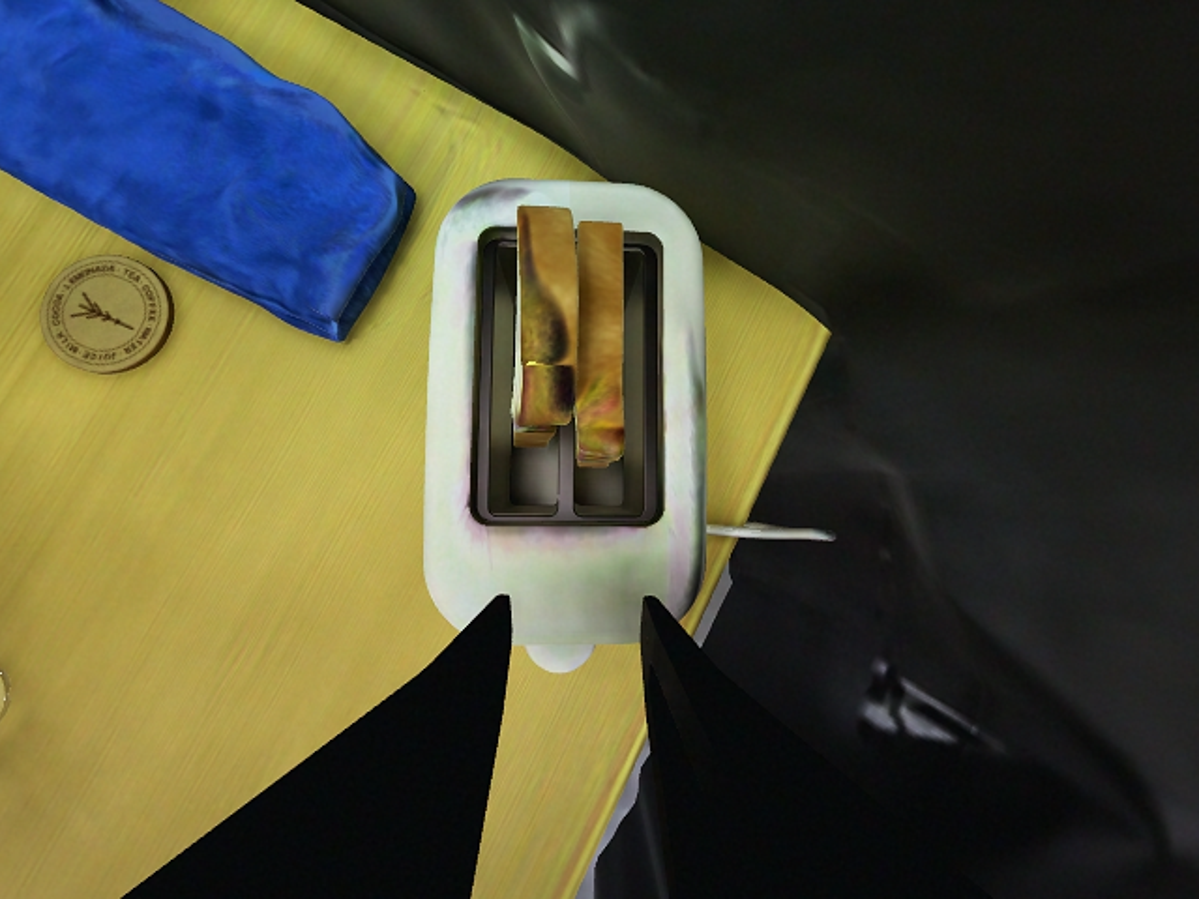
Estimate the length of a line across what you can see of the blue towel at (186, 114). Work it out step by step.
Real size ≈ 17.6 cm
Opposite edges: (122, 237), (226, 39)
Apparent size = √((226 - 122)² + (237 - 39)²) = 224 px
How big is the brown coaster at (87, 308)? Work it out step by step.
Real size ≈ 9.6 cm
Opposite edges: (106, 254), (106, 374)
Apparent size = 374 - 254 = 120 px
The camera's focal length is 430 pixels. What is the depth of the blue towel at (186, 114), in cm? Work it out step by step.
Depth = focal length × real size / apparent size = 430 × 17.6 / 224 = 33.8 cm
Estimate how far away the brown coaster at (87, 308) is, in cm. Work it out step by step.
Depth = focal length × real size / apparent size = 430 × 9.6 / 120 = 34.4 cm
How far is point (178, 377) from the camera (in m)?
0.344
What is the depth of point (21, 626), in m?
0.324
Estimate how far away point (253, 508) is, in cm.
34.0
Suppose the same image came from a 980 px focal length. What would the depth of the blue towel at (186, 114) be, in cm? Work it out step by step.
Depth = focal length × real size / apparent size = 980 × 17.6 / 224 = 77.0 cm
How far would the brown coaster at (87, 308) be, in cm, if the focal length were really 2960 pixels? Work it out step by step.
Depth = focal length × real size / apparent size = 2960 × 9.6 / 120 = 236.8 cm
